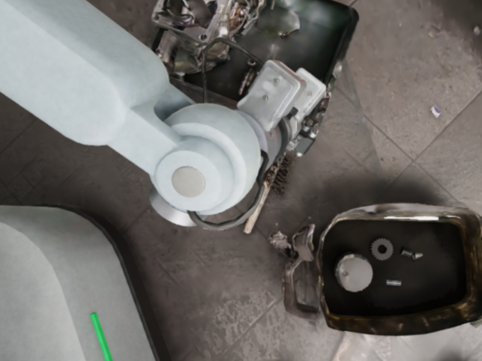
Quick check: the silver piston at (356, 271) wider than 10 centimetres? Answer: no
